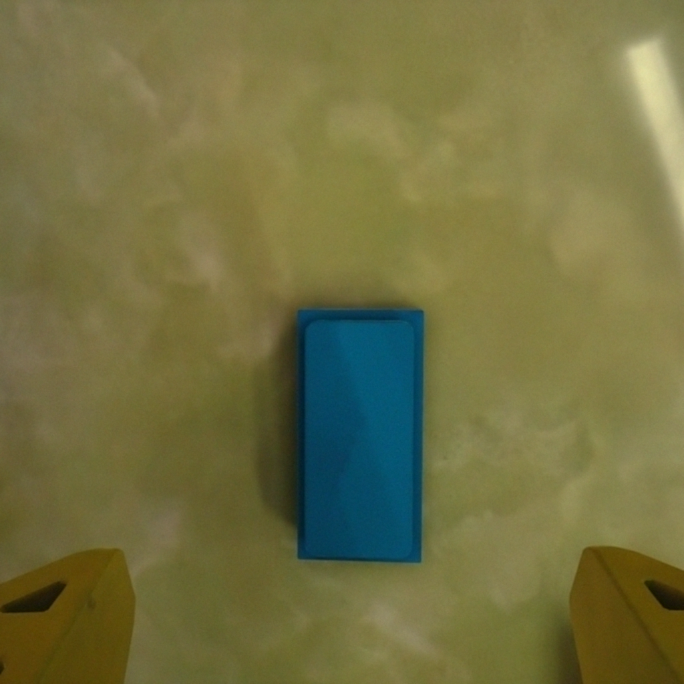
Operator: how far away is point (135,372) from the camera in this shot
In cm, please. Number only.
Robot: 22.0
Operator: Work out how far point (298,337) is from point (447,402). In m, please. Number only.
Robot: 0.047
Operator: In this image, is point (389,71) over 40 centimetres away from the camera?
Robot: No.
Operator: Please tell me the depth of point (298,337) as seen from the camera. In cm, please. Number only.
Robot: 19.5
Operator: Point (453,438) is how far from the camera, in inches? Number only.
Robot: 8.4
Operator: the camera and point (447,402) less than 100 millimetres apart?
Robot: No.
